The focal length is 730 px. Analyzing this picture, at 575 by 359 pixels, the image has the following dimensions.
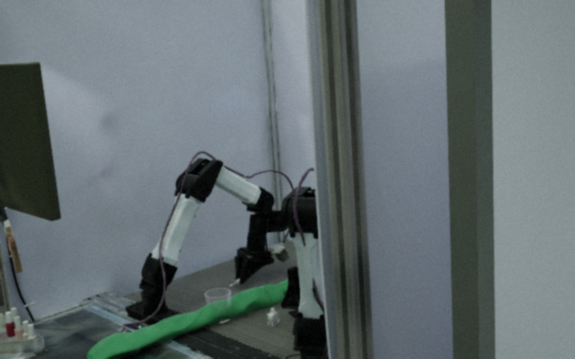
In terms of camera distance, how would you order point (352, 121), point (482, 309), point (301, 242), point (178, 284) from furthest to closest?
1. point (178, 284)
2. point (301, 242)
3. point (352, 121)
4. point (482, 309)

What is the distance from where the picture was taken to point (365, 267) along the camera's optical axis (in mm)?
1076

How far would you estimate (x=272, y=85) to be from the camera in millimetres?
2622

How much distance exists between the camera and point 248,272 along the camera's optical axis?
2213mm

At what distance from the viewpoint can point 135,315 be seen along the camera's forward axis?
202.7 centimetres

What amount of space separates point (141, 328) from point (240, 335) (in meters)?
0.257

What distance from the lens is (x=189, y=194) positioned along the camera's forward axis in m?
2.000

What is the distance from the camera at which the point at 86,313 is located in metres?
2.093

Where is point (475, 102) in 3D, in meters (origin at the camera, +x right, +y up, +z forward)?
(0.225, 0.092, 0.870)

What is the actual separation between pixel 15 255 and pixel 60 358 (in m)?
0.291

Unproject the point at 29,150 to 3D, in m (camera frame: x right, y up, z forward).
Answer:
(-0.526, 0.059, 1.482)

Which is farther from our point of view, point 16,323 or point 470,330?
point 16,323

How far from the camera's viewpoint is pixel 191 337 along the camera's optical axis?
1866 mm

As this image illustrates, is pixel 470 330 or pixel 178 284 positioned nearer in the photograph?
pixel 470 330

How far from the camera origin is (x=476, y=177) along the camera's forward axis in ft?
2.913

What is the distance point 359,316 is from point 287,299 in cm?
77.6

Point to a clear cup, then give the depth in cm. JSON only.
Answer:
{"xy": [217, 302], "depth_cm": 193.7}

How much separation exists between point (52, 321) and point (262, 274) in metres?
0.655
